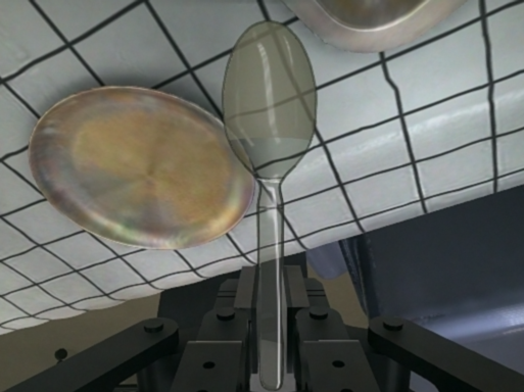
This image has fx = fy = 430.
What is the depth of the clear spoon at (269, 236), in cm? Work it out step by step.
True size ≈ 13.1 cm
Opposite edges: (269, 19), (269, 390)
Apparent size = 390 - 19 = 371 px
Distance from the camera = focal length * true size / apparent size = 430 * 13.1 / 371 = 15.2 cm
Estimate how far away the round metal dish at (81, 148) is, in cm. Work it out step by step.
True size ≈ 13.5 cm
Opposite edges: (30, 136), (253, 199)
Apparent size = sqrt((253 - 30)^2 + (199 - 136)^2) = 232 px
Distance from the camera = focal length * true size / apparent size = 430 * 13.5 / 232 = 25.0 cm
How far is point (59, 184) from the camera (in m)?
0.278
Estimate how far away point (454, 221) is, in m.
0.459
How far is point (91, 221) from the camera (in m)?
0.303
